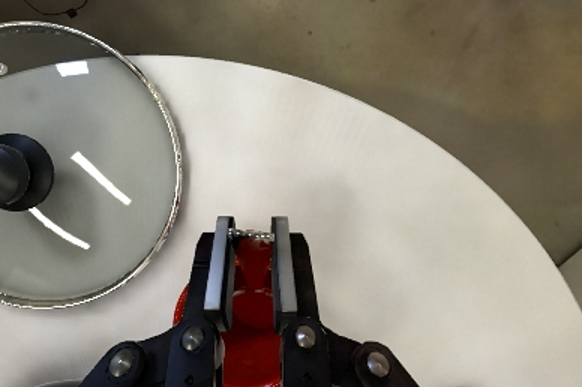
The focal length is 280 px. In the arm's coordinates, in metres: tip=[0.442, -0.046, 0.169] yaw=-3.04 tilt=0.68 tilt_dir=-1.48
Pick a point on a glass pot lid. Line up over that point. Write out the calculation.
Glass pot lid: pixel (56, 174)
Going straight down, the gripper lands at: (255, 183)
Error right in the picture ~ -0.155 m
Error up in the picture ~ 0.013 m
Picture right, in the arm's axes = (cos(yaw), sin(yaw)) = (cos(-3.04), sin(-3.04)) = (-0.995, -0.101)
Picture up, in the arm's axes = (-sin(yaw), cos(yaw)) = (0.101, -0.995)
Move = error right * picture right + error up * picture up = -0.155 * (-0.995, -0.101) + 0.013 * (0.101, -0.995) = (0.156, 0.003) m
New position = tip + move = (0.442, -0.046) + (0.156, 0.003) = (0.598, -0.043) m
Length of the move = sqrt(0.156**2 + 0.003**2) = 0.156 m
Lined up to begin with (within 0.02 m)? 0.156 >= 0.02, so no
